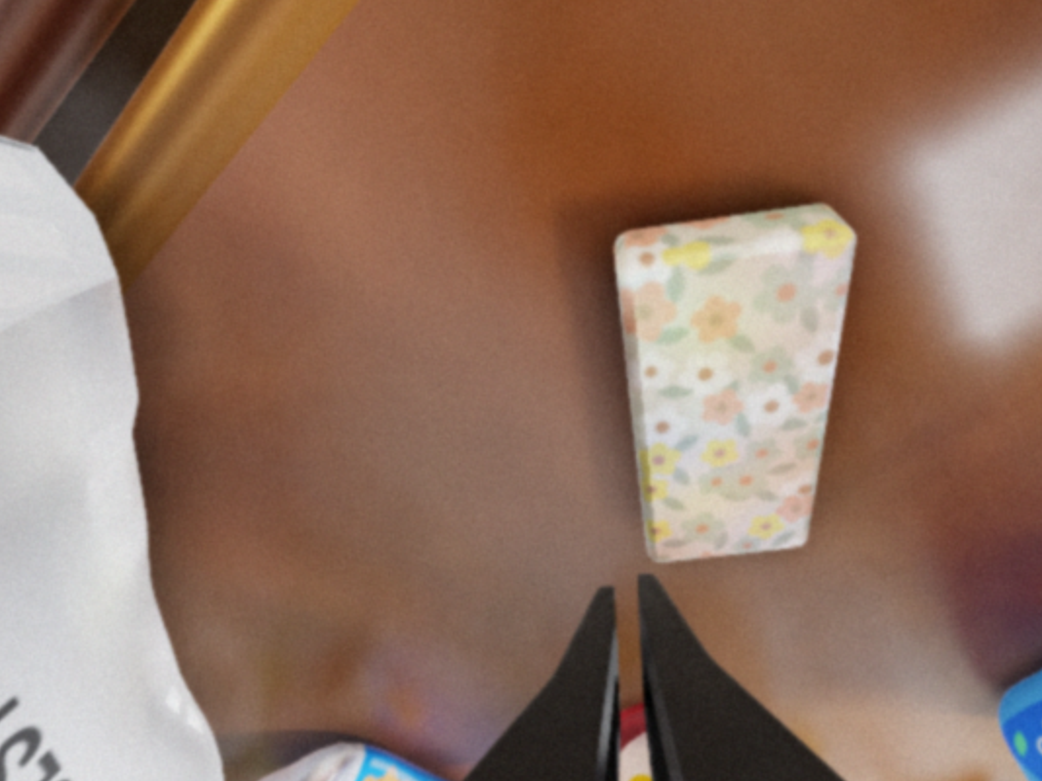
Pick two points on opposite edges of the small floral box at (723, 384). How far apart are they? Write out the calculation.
Physical size ~ 5.3 cm
Endpoints: (630, 395), (834, 372)
Apparent size = sqrt((834 - 630)**2 + (395 - 372)**2) = 205 px
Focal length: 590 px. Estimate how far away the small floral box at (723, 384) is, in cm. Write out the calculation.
Distance from the camera = focal length * physical size / apparent size = 590 * 5.3 / 205 = 15.3 cm
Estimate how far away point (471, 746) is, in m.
0.333
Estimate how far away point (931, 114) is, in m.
0.132
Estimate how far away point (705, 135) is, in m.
0.133
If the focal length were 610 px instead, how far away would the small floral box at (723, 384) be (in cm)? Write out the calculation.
Distance from the camera = focal length * physical size / apparent size = 610 * 5.3 / 205 = 15.8 cm
